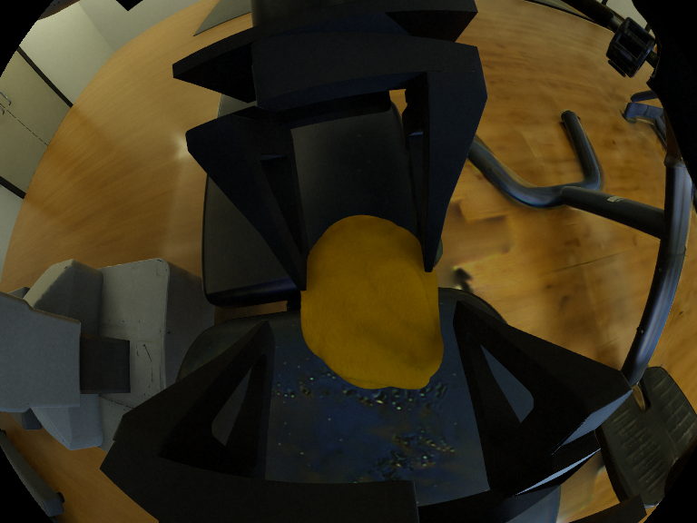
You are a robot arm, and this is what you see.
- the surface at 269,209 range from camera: 9.0 cm
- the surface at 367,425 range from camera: 18.8 cm
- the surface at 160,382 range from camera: 41.6 cm
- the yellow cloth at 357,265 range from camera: 11.5 cm
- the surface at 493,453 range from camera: 7.1 cm
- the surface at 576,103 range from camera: 82.4 cm
